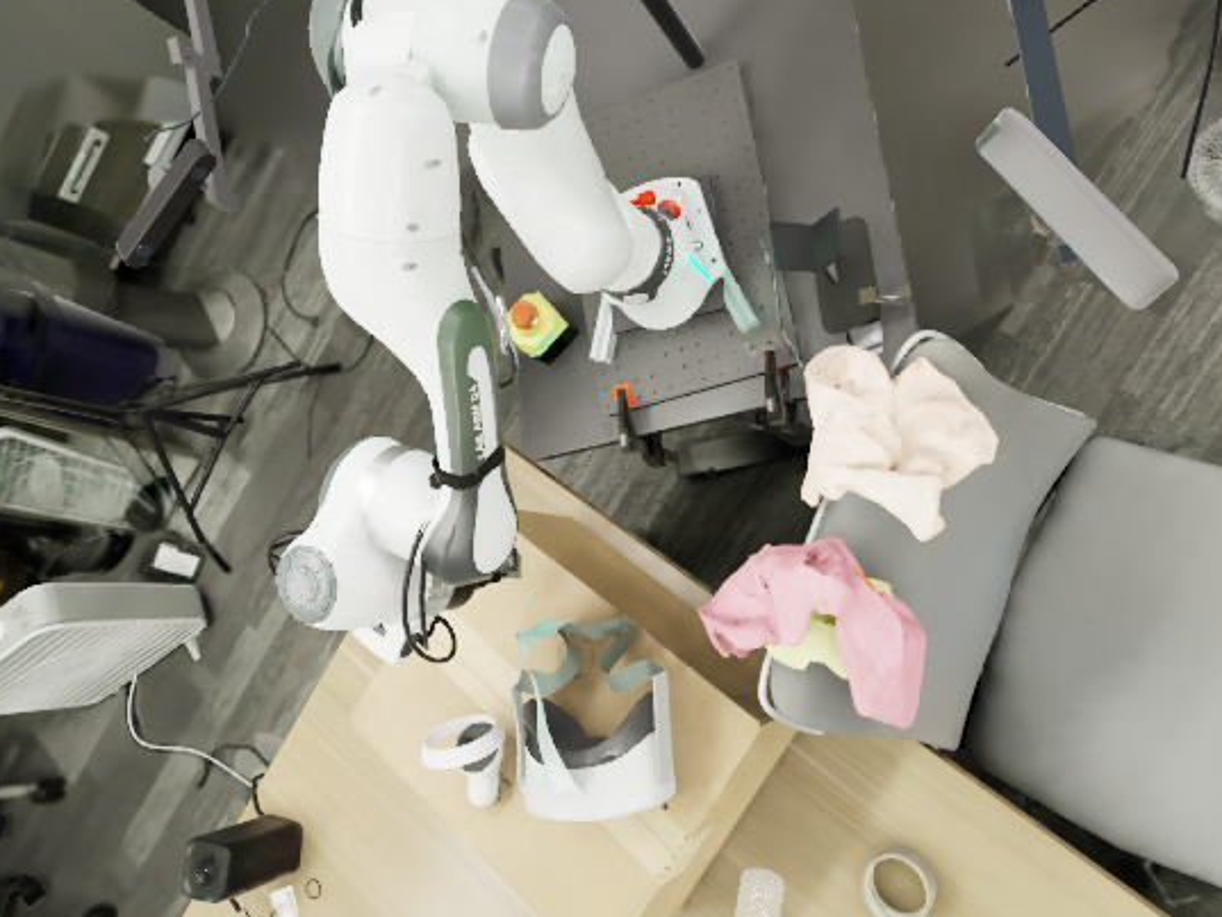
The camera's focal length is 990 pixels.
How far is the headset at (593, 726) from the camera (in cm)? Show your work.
True span ≈ 22.1 cm
Edges: (585, 623), (601, 818)
Apparent span = sqrt((601 - 585)^2 + (818 - 623)^2) = 196 px
Distance from the camera = focal length * true span / apparent span = 990 * 22.1 / 196 = 111.6 cm
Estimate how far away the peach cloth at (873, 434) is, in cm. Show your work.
True span ≈ 16.6 cm
Edges: (810, 414), (975, 466)
Apparent span = sqrt((975 - 810)^2 + (466 - 414)^2) = 173 px
Distance from the camera = focal length * true span / apparent span = 990 * 16.6 / 173 = 95.0 cm
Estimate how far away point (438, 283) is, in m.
0.782
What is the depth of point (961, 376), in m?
1.031
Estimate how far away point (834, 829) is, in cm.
131.2
